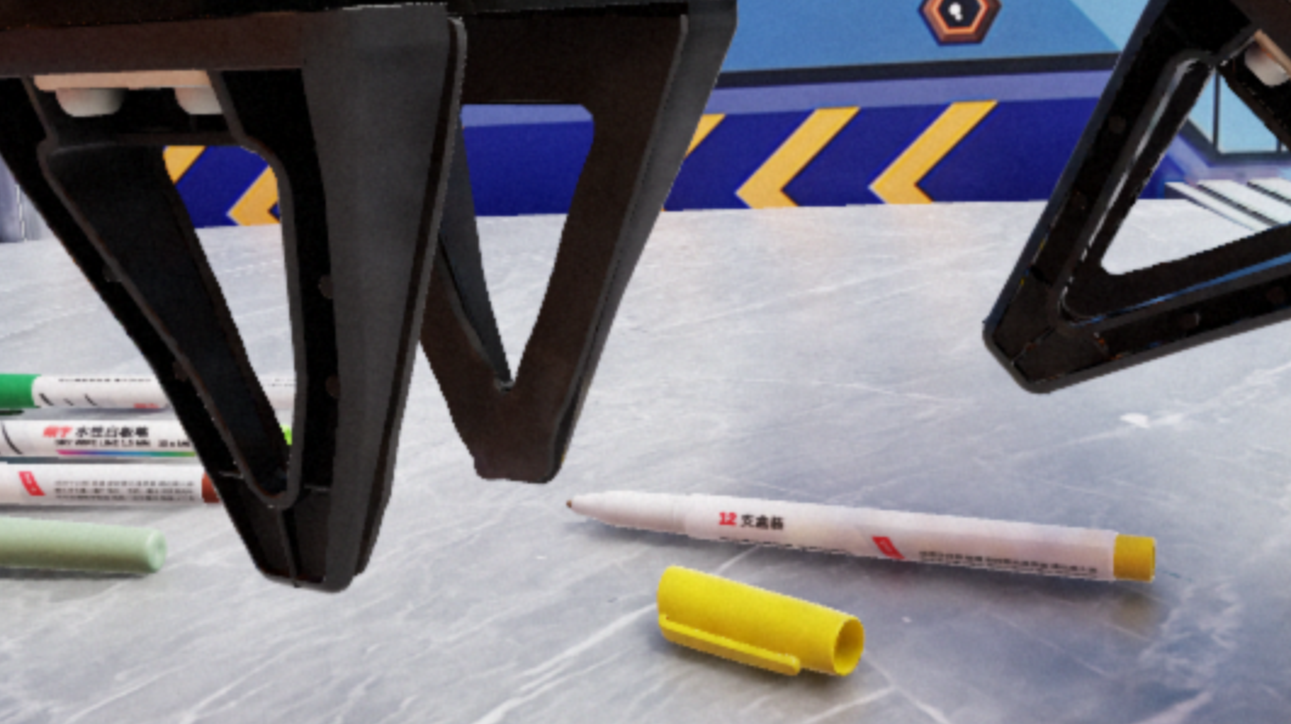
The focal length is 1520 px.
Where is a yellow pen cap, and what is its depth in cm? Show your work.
Position in the image: (759, 630)
Endpoints: (656, 598), (860, 656)
Span in the image = √((860 - 656)² + (656 - 598)²) = 212 px
Physical span ≈ 4.0 cm
Distance = focal length · physical span / span in the image = 1520 · 4.0 / 212 = 28.7 cm
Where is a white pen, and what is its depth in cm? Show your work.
Position in the image: (878, 530)
Endpoints: (566, 505), (1154, 559)
Span in the image = √((1154 - 566)² + (559 - 505)²) = 590 px
Physical span ≈ 12.9 cm
Distance = focal length · physical span / span in the image = 1520 · 12.9 / 590 = 33.2 cm
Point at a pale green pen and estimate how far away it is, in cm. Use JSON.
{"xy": [98, 555], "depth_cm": 33.4}
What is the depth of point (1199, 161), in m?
0.924
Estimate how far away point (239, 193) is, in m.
0.989
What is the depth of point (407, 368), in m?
0.185
